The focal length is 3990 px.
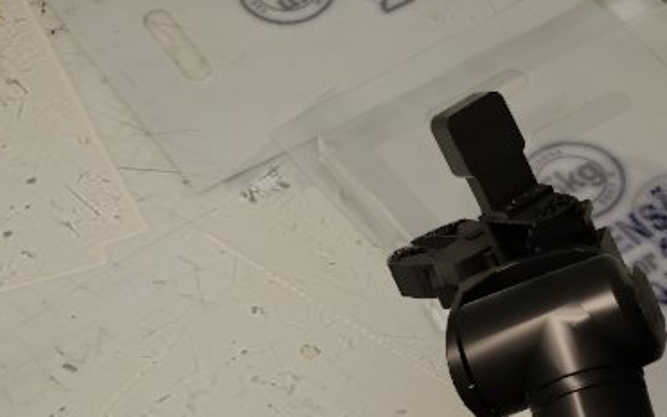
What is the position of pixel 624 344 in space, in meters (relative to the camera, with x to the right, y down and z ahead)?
(0.182, 0.085, 2.499)

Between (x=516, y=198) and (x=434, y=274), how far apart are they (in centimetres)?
12.6

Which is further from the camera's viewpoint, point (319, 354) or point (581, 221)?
point (319, 354)

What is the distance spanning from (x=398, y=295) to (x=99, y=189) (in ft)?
0.818

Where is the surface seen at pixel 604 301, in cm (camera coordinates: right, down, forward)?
(17.0, 5.8, 249.7)

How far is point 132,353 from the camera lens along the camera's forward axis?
2.924m

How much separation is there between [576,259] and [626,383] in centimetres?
11.7

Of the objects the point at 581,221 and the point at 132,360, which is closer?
the point at 581,221

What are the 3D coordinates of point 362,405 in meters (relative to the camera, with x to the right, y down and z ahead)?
(0.021, 0.142, 2.888)

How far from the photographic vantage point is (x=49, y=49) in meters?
3.121

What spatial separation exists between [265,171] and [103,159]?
12.4 centimetres

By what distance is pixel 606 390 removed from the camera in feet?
8.160

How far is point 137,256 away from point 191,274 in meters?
0.045

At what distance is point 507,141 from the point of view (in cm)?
264.7

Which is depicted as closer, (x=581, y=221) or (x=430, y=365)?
(x=581, y=221)

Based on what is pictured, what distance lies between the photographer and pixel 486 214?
265.7 centimetres

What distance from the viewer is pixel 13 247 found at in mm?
2992

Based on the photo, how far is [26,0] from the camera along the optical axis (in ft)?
10.353

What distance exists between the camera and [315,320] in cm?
293.9

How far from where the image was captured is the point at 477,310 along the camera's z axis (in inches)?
99.89

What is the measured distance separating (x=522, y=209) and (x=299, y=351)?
1.118 ft
